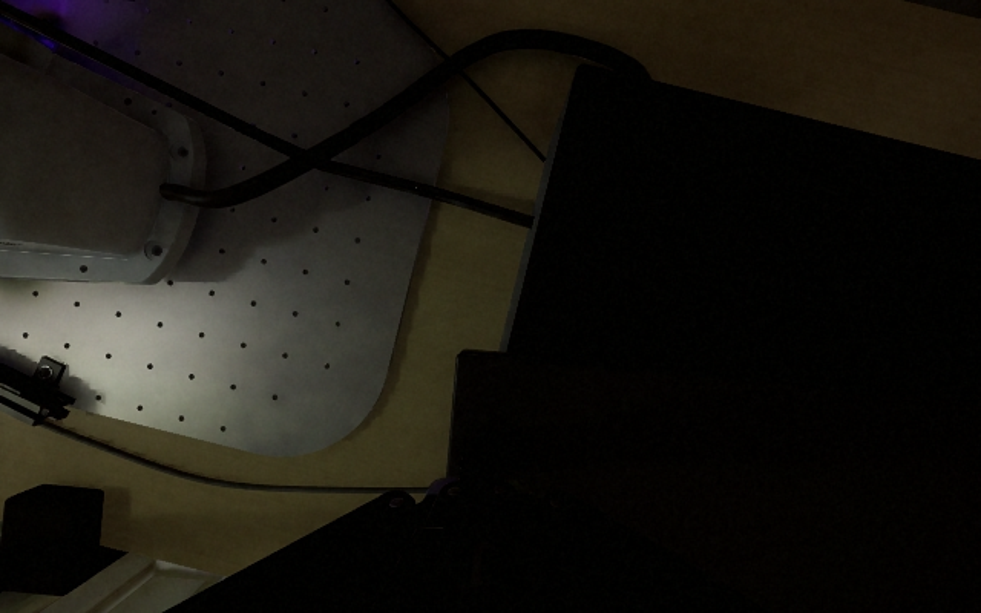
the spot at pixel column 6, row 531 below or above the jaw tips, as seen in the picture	below
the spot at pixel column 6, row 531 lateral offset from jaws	left by 40 centimeters
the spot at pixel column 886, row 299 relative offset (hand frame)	right by 24 centimeters / up by 8 centimeters / forward by 3 centimeters
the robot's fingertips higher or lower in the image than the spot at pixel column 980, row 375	lower
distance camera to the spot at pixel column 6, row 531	24 centimeters
